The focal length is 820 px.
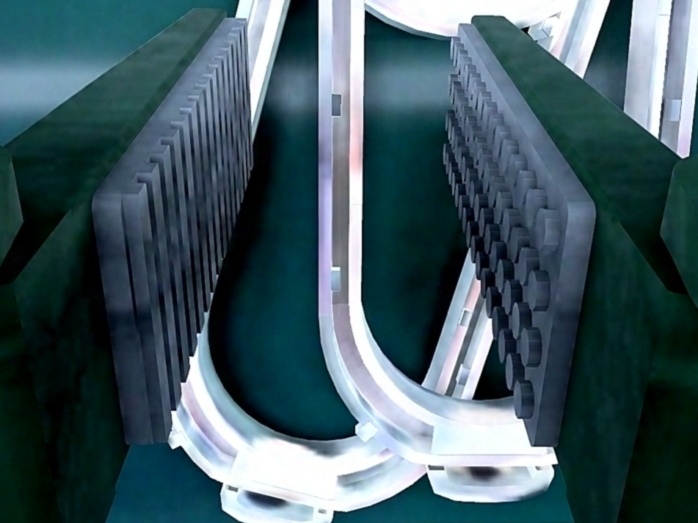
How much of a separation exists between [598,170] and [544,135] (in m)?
0.011

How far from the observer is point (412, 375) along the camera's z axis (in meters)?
0.176

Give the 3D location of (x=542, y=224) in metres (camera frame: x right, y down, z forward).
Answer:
(0.014, -0.003, 0.060)

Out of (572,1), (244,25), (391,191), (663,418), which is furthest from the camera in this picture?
(391,191)

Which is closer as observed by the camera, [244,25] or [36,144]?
[36,144]

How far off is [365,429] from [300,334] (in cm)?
3.3

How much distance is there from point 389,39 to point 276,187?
0.037m

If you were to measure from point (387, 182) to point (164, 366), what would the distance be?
0.351 ft

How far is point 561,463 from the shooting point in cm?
6.4

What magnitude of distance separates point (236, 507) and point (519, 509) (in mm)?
64

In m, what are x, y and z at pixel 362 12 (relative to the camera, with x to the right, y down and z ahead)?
(0.002, -0.040, 0.134)

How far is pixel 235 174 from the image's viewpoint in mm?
105

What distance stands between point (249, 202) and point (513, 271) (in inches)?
3.97

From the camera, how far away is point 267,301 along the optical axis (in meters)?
0.172

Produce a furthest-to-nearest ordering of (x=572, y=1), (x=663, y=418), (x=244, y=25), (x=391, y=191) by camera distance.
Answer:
(x=391, y=191), (x=572, y=1), (x=244, y=25), (x=663, y=418)

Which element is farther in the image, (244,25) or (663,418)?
(244,25)

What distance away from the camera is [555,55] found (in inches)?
5.86

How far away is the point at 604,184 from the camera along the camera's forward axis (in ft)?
0.188

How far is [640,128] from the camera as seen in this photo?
0.069m

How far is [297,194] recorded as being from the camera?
0.549 ft

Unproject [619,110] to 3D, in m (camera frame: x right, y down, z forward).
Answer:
(0.025, -0.014, 0.074)

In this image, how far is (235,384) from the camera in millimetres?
176
